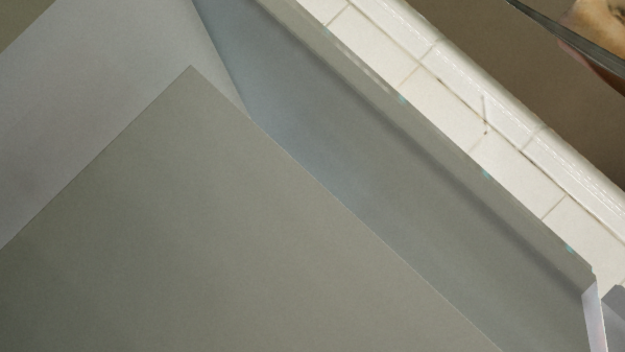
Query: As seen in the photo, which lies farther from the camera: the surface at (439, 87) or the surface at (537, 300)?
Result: I'd go with the surface at (439, 87).
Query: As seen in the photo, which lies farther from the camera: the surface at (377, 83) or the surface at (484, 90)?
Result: I'd go with the surface at (484, 90).
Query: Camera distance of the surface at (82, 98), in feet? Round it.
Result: The depth is 5ft.
